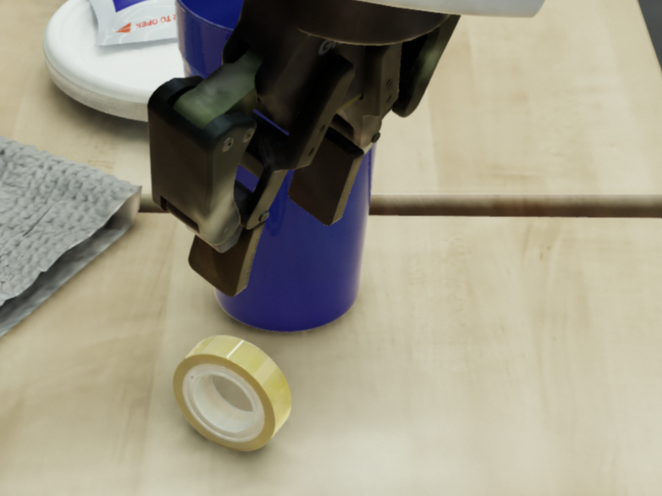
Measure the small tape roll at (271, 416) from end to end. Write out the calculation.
Real size ≈ 4.5 cm
Edge pixels: (189, 352), (275, 433)
Apparent size = √((275 − 189)² + (433 − 352)²) = 118 px
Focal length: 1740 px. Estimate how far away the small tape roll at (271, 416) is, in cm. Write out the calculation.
Depth = focal length × real size / apparent size = 1740 × 4.5 / 118 = 66.4 cm
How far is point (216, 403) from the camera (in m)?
0.68
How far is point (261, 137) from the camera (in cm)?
55.8
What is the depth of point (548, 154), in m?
0.87
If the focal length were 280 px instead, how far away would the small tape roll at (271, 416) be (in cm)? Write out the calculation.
Depth = focal length × real size / apparent size = 280 × 4.5 / 118 = 10.7 cm
